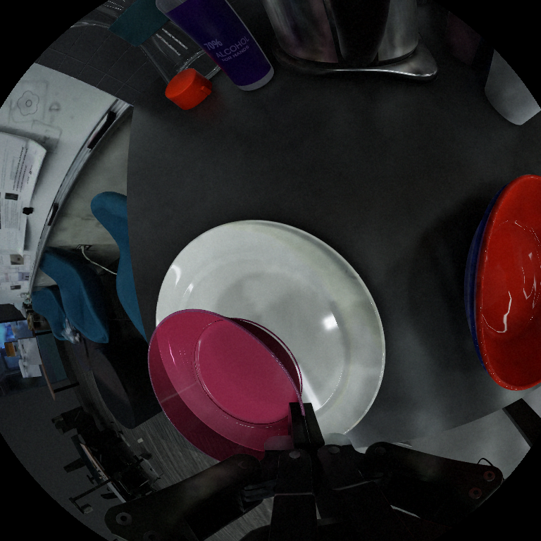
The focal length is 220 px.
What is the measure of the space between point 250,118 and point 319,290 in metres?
0.180

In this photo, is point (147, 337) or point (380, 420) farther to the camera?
point (147, 337)

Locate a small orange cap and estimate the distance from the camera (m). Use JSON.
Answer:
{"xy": [184, 94], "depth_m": 0.185}

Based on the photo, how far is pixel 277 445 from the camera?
0.071 meters

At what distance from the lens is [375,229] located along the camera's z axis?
0.145m

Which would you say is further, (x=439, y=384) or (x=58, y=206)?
(x=58, y=206)

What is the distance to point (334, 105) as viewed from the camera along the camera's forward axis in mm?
150

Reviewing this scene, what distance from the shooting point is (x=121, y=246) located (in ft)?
2.141

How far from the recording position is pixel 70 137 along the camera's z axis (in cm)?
37.5

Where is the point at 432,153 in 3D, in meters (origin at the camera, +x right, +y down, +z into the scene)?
(0.129, -0.094, 0.122)

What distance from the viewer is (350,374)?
0.147 metres

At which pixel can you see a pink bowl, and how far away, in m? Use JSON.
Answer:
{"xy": [182, 376], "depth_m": 0.155}

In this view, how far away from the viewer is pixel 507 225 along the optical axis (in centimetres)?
9.1

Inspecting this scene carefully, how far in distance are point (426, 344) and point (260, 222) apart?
0.161 m

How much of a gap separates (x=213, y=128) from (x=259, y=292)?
0.610ft

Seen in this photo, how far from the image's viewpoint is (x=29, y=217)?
559 mm

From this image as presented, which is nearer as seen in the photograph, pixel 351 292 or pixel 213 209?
pixel 351 292

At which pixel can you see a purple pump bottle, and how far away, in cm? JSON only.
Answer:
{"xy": [237, 53], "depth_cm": 12.4}

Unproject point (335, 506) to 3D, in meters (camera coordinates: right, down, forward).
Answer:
(0.020, 0.071, 0.035)

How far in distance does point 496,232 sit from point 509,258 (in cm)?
2.3
